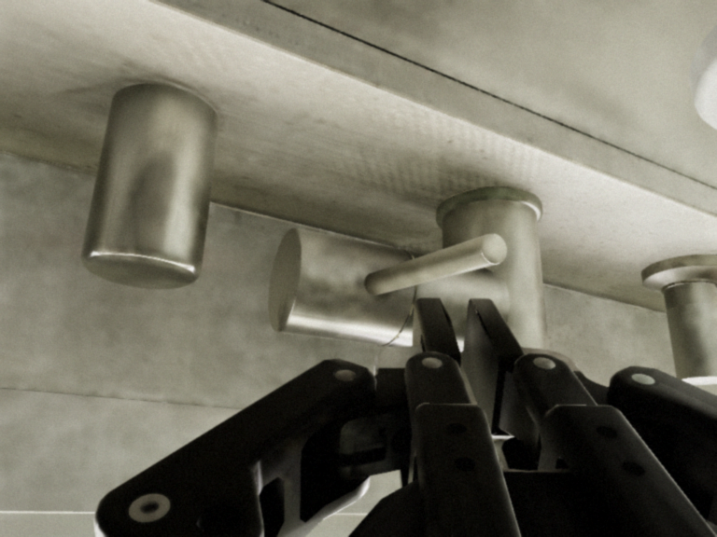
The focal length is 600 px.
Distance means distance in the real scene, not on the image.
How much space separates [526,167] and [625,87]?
0.264 ft

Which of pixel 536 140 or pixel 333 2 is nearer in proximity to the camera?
pixel 333 2

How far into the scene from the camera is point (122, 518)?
8.0 cm

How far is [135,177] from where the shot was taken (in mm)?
206

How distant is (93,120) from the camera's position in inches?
9.57

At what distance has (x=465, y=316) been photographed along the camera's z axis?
0.844ft

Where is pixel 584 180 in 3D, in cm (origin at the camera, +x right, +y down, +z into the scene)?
(10.5, -4.1, 27.8)

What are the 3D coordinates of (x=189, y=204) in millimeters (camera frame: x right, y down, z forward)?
(-60, -23, 213)

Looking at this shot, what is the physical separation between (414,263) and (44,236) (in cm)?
17.1

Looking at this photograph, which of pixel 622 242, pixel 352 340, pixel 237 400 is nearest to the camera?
pixel 352 340

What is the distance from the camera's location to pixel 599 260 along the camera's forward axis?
0.37 meters

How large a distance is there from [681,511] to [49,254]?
0.859 ft

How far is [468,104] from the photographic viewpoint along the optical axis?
239 mm

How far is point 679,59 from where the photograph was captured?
1.086ft

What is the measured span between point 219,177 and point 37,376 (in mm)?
117

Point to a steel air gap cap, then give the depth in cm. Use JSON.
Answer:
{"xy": [180, 144], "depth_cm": 21.6}

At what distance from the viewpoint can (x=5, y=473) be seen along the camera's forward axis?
0.773ft
